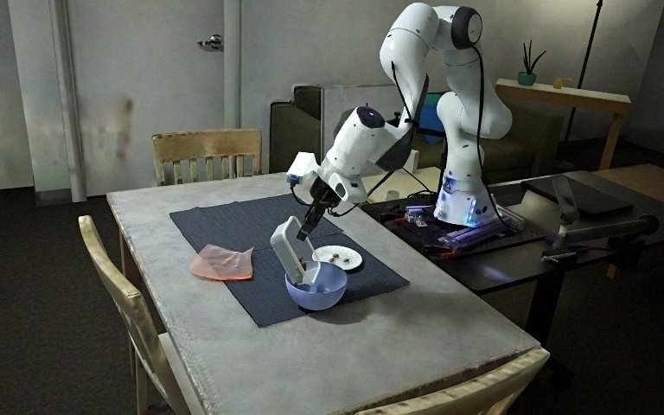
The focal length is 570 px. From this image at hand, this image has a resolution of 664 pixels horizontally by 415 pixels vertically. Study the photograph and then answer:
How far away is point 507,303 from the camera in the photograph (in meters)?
2.861

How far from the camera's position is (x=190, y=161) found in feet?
7.057

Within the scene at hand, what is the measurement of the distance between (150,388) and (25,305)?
84.1 cm

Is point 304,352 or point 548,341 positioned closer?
point 304,352

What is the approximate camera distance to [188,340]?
4.018 ft

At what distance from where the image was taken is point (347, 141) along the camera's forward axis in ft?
3.950

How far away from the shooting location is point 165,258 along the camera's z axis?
153.2 cm

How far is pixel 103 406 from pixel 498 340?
1459 mm

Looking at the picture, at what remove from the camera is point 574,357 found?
8.203 feet

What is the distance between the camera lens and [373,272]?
154.3 cm

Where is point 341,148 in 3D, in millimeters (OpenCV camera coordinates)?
(19, -127, 1217)

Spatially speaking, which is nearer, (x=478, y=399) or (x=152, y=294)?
(x=478, y=399)

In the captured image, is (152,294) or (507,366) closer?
(507,366)

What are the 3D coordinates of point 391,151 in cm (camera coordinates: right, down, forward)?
(13.3, -12.6, 128.1)

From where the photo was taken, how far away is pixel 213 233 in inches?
66.42

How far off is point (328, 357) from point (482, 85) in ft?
2.756

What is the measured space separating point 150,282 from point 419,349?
2.237 ft

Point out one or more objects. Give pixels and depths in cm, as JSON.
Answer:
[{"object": "clear plastic box", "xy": [289, 260], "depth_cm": 130.7}, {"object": "chair", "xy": [162, 148], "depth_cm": 207.5}]
